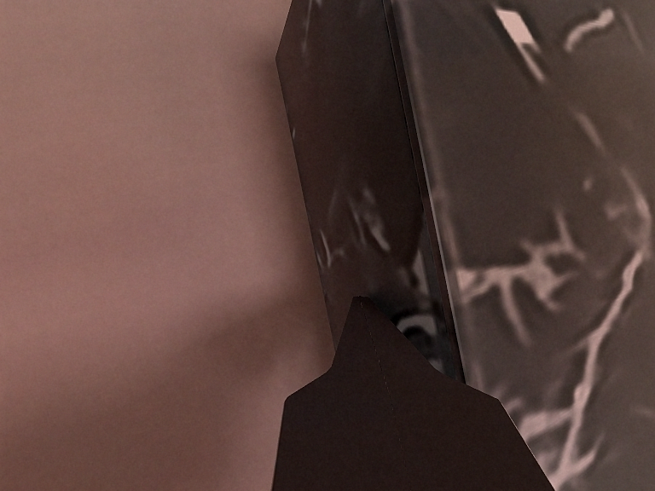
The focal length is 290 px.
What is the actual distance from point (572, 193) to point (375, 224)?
1.41 inches

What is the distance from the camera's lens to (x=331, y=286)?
0.284 feet

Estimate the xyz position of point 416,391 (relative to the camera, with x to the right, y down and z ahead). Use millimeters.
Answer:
(11, 17, 35)

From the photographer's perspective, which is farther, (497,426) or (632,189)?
(632,189)

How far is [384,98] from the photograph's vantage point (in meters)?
0.047

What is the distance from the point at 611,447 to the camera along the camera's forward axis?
0.176 ft

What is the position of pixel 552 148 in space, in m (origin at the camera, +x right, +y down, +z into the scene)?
(0.040, -0.017, 0.052)

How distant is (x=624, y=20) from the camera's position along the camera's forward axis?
63 mm

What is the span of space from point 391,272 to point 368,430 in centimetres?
2.9

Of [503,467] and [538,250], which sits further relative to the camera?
[538,250]

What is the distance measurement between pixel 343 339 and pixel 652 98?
0.086m

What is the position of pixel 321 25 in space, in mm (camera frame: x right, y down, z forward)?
(-1, -46, 61)

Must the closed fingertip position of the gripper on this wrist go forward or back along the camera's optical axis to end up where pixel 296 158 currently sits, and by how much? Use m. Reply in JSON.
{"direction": "forward", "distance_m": 0.022}

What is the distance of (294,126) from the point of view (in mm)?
89

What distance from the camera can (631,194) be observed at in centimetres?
6.0

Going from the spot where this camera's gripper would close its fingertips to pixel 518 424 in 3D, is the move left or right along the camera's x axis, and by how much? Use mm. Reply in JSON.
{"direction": "right", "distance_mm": 22}

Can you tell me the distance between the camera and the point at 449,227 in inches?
1.69

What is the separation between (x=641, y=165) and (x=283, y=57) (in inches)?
3.59

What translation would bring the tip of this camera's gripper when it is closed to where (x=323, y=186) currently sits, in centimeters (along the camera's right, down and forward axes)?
(-0.8, -2.8, 0.6)

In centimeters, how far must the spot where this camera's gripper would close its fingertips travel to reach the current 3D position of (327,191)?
2.8

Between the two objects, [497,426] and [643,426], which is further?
[643,426]

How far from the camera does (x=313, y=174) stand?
8.2 cm

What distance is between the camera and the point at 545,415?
4.8cm

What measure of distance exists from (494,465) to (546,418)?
0.030 metres

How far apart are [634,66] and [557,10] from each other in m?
0.025
